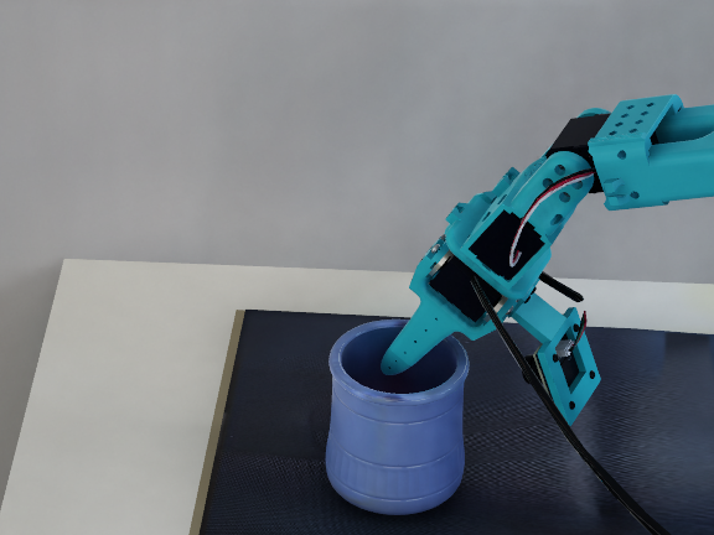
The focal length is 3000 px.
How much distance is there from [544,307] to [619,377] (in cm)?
13.6

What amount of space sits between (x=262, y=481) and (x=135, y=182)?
21.4 centimetres

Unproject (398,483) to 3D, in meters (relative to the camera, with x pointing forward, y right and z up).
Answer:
(1.458, 0.020, -0.105)

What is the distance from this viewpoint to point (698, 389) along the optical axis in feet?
5.147

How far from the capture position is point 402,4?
156.0 cm

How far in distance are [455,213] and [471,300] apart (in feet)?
0.137

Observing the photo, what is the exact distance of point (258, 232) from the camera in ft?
5.388

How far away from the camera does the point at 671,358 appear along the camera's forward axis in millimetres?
1591

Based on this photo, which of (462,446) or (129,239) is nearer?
(462,446)

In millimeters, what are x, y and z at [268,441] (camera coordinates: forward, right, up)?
(1522, -45, -88)

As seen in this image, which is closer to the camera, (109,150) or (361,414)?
(361,414)

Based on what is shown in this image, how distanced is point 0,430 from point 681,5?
0.469 meters

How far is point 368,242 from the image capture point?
1.644 meters

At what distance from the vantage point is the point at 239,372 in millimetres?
1571

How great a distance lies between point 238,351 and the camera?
1.586m

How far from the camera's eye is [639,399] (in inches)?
61.43

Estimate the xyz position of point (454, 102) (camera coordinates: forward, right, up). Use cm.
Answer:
(159.2, 5.2, 8.8)

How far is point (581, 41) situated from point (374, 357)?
0.692 feet

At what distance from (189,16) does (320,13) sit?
69 millimetres

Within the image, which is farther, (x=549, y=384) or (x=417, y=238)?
(x=417, y=238)

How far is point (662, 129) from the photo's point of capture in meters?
1.374
